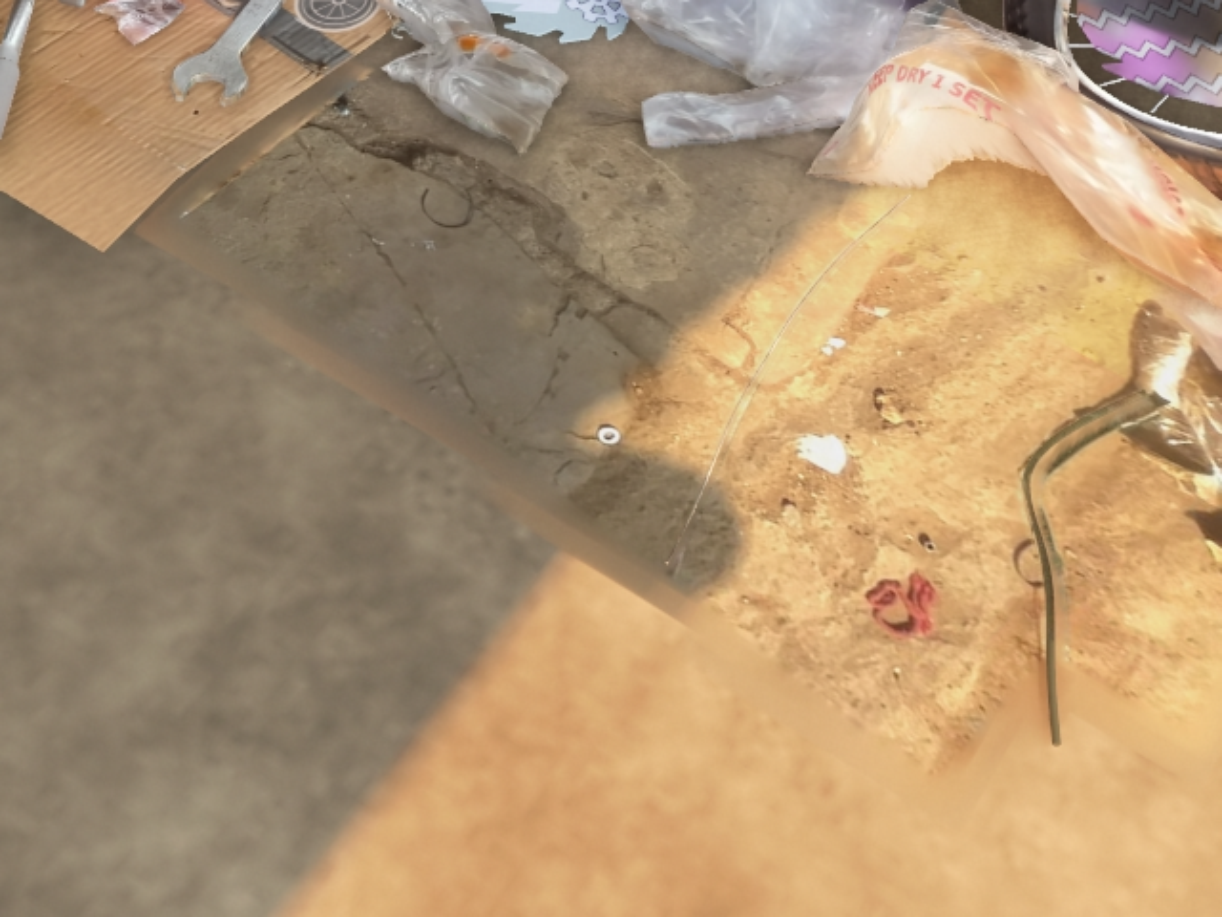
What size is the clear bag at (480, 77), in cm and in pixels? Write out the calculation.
Actual size ≈ 14.3 cm
Edges: (424, 46), (546, 114)
Size in the image = √((546 - 424)² + (114 - 46)²) = 140 px
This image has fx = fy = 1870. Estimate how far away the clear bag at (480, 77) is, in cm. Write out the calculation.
Distance = focal length · actual size / size in the image = 1870 · 14.3 / 140 = 191.0 cm
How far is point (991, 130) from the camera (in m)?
1.789
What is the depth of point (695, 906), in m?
1.401
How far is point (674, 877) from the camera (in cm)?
141.1
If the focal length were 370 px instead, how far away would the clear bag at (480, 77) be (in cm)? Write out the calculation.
Distance = focal length · actual size / size in the image = 370 · 14.3 / 140 = 37.8 cm
